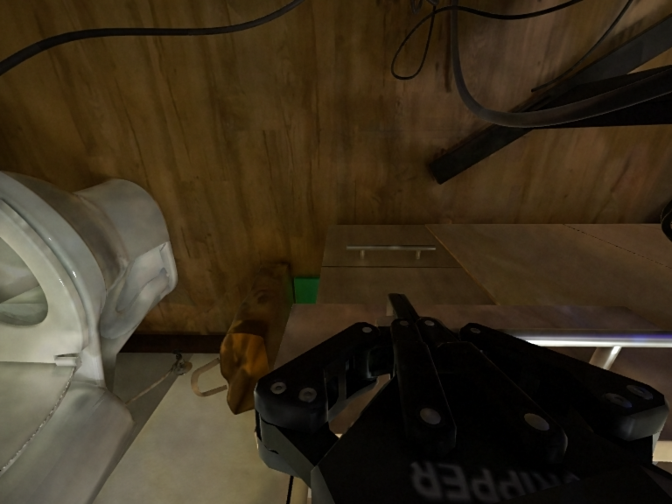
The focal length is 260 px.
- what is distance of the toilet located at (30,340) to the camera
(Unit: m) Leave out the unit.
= 0.608
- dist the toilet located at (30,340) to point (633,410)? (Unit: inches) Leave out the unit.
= 38.4
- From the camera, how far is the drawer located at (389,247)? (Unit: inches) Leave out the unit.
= 22.6
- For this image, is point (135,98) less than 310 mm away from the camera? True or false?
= false
